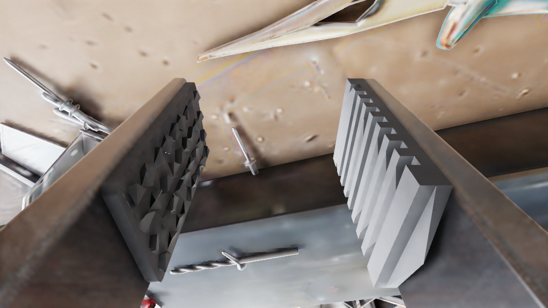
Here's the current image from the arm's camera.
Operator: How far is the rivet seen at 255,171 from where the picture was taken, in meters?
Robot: 0.168 meters
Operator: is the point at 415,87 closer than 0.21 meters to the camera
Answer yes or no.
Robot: Yes
